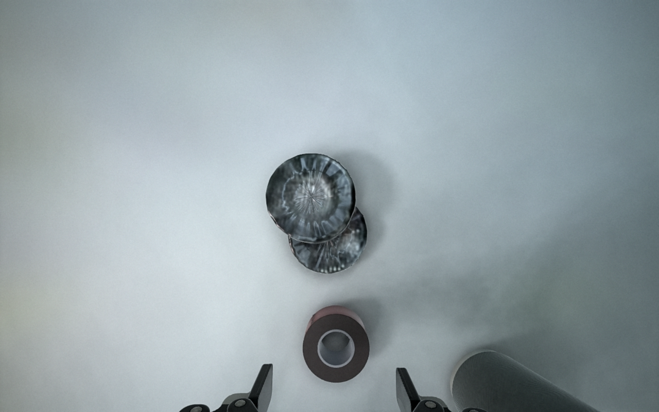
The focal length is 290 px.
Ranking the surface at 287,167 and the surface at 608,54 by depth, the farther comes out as the surface at 608,54.
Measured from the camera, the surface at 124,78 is 26.7 cm away.
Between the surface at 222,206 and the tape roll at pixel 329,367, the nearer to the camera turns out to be the tape roll at pixel 329,367.
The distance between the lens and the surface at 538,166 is 26.3 cm.
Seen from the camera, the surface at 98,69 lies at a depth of 26.8 cm.
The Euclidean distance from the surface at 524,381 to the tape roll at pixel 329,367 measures 13.4 cm.
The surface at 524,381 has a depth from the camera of 19.1 cm.
